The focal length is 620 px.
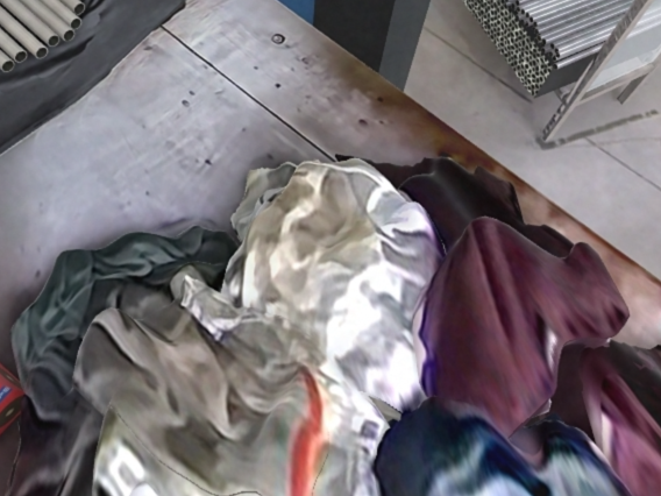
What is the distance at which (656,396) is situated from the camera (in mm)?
432

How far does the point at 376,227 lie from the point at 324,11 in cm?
66.5

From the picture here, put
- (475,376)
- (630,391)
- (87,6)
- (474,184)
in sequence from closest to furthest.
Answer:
(475,376) → (630,391) → (474,184) → (87,6)

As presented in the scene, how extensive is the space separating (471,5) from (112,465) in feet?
4.11

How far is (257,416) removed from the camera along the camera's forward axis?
15.72 inches

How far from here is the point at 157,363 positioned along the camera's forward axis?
404mm

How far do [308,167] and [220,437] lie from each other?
205 mm

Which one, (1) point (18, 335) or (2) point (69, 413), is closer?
(2) point (69, 413)

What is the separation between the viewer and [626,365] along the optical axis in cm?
43.2

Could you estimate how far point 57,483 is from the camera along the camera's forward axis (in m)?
0.39

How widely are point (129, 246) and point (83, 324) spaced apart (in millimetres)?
72

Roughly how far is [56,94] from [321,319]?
1.119 feet

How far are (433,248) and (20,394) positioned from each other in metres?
0.30

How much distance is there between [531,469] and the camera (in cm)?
37.8

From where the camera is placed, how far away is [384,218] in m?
0.45

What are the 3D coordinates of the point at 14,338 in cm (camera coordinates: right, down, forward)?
(-22.8, 6.5, 45.7)

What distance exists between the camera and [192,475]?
0.37 metres

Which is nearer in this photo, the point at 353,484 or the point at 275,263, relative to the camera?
the point at 353,484

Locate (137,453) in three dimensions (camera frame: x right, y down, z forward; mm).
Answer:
(-110, 118, 365)

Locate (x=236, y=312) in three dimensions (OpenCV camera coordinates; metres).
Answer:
(-0.066, 0.045, 0.445)

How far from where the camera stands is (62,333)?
0.44 metres

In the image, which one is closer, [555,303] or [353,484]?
[353,484]

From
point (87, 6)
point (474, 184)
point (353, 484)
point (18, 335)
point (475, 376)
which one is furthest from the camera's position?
point (87, 6)
